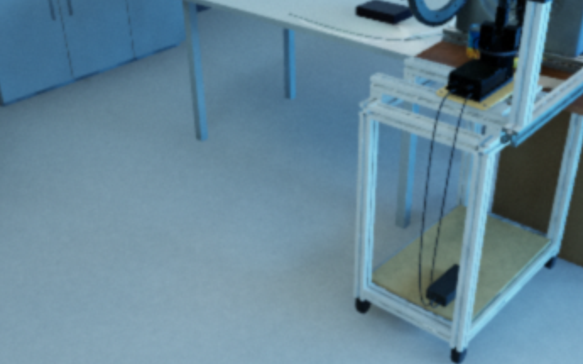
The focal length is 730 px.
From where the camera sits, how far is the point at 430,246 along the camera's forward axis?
2.338 meters

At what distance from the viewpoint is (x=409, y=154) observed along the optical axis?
2504mm

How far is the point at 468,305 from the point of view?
6.316 feet

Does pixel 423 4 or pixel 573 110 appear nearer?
pixel 573 110

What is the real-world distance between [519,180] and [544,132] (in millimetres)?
206

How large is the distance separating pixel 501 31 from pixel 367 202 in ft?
1.898

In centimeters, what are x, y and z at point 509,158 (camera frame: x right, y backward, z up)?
(74.2, -246.9, 8.0)

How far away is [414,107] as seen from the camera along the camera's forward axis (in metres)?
2.422

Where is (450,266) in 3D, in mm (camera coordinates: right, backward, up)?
(493, -2242, -263)

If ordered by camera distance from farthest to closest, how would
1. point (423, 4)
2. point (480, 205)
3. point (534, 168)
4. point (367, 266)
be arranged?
point (534, 168) > point (367, 266) > point (423, 4) > point (480, 205)

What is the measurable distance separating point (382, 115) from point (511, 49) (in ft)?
1.153

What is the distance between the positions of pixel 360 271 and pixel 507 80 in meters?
0.716

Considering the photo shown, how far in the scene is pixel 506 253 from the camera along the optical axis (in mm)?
2298

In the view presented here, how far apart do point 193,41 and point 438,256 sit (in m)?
1.433

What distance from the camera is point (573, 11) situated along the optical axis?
76.07 inches

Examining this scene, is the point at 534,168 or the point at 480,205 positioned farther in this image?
the point at 534,168

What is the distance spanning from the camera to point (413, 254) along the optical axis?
2.300 meters

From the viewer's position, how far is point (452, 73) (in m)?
1.723

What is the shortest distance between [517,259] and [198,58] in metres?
1.597

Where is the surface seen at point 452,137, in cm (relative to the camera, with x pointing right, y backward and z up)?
(38.5, -174.1, 10.5)

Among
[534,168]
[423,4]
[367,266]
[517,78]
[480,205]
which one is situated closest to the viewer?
[517,78]

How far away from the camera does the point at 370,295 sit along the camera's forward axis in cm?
216.4
